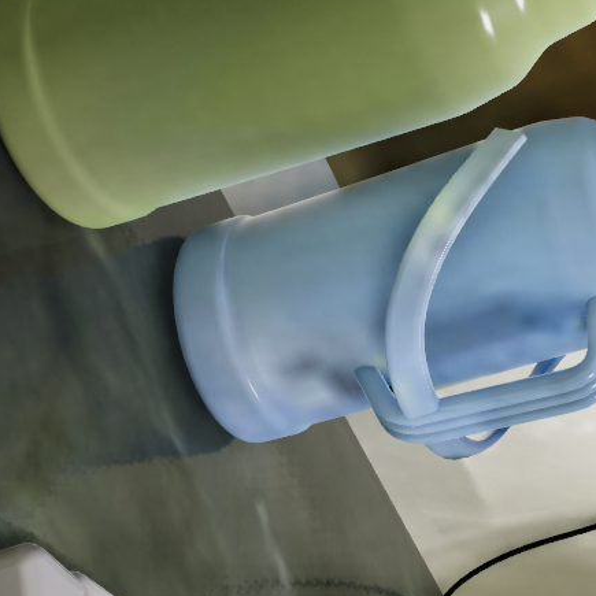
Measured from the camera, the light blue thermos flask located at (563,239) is 70.5 centimeters away.
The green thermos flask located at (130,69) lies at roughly 63.6 centimeters from the camera.
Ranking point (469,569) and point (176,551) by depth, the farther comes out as point (469,569).
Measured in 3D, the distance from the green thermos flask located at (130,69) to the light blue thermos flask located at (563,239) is 27.5 centimeters.
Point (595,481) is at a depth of 108.8 centimeters.
